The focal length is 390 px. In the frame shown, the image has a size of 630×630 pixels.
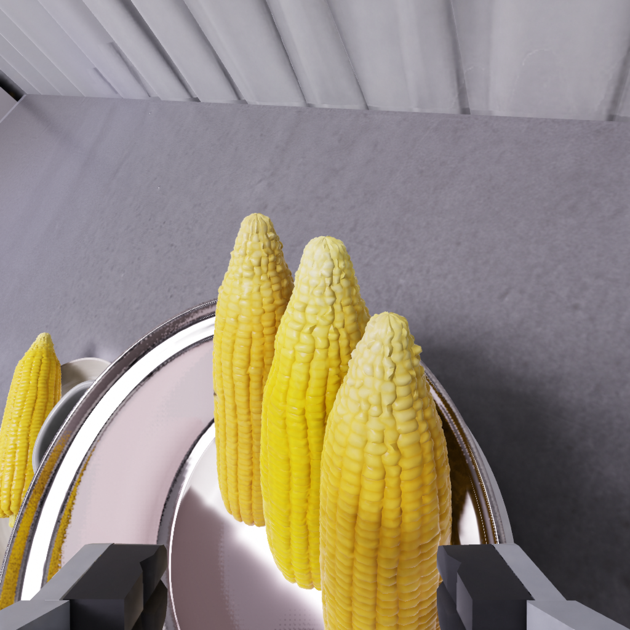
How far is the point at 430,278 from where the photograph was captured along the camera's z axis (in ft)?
1.10

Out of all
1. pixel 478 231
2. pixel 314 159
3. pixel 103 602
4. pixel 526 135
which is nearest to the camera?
pixel 103 602

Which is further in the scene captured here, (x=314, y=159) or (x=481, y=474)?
(x=314, y=159)

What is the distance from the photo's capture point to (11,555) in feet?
0.67

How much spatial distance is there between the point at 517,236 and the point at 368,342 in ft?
0.88

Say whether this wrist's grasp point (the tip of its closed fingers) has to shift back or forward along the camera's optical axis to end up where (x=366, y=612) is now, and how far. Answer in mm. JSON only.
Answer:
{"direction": "forward", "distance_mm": 56}

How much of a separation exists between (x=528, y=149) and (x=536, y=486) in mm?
288

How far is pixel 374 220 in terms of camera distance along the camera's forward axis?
39.0 centimetres

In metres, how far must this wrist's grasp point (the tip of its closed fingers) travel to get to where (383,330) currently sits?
0.06

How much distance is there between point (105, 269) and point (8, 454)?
260 mm

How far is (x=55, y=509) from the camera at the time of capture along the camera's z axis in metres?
0.22

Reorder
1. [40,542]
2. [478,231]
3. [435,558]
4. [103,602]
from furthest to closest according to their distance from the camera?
[478,231] → [40,542] → [435,558] → [103,602]

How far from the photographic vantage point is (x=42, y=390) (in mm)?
389

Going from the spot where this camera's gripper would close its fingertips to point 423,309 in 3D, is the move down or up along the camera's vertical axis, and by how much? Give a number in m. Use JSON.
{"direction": "up", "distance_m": 0.057}

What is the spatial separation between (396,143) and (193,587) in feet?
1.43

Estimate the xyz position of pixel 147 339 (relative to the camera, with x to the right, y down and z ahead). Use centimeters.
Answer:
(-10.2, 1.5, 23.8)

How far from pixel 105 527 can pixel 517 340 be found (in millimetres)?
301

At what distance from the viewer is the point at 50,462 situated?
0.739ft

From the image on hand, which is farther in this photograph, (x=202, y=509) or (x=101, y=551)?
(x=202, y=509)

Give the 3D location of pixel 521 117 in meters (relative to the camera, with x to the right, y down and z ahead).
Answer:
(0.199, -0.190, 0.376)

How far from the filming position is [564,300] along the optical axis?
0.29 metres

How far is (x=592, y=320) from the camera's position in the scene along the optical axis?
27.3cm

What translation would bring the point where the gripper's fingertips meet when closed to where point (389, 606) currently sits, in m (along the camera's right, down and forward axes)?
(0.028, 0.046, 0.053)

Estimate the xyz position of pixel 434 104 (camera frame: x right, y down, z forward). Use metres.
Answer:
(0.129, -0.228, 0.423)

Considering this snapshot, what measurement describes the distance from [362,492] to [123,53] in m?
0.81

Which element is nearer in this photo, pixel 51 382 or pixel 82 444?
pixel 82 444

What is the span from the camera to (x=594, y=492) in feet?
0.76
